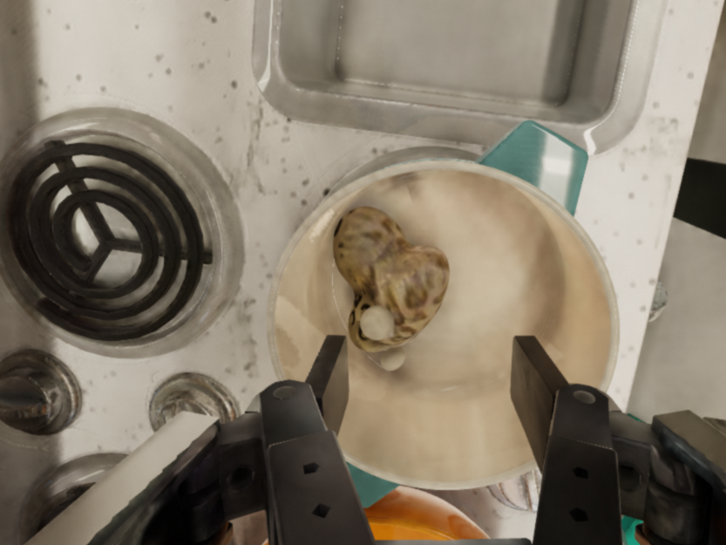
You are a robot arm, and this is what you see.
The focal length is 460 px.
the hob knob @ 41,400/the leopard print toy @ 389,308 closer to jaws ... leopard print toy
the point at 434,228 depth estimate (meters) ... 0.21
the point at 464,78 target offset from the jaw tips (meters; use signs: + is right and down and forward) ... [0.03, -0.10, 0.15]
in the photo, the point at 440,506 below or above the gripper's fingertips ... below
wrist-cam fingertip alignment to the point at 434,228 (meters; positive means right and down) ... [0.00, -0.03]
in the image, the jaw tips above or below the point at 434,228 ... below
